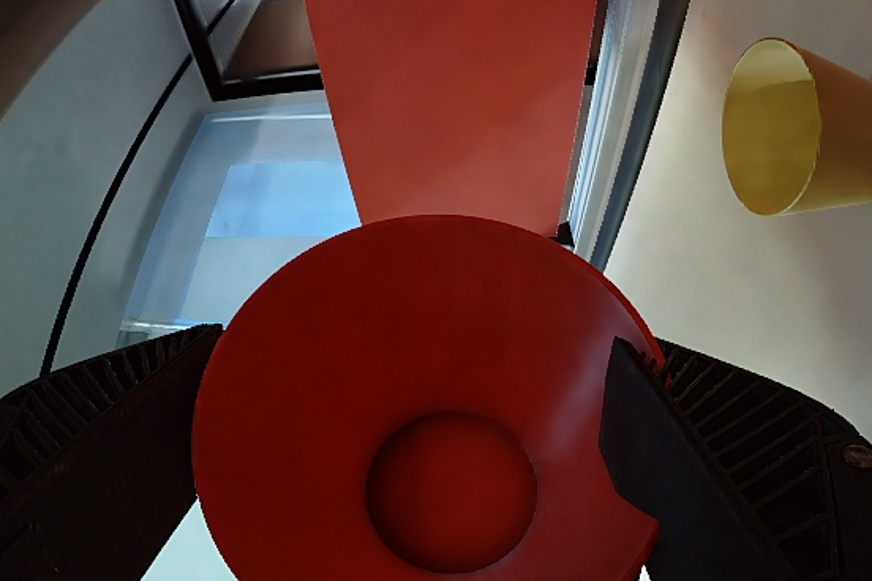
The forward offset of the yellow plastic cup at (784, 127) from the gripper's fingertips along the tool axis is 113 mm.
Lining up the fingers on the yellow plastic cup at (784, 127) means moving them 161 mm to the right and 63 mm up.
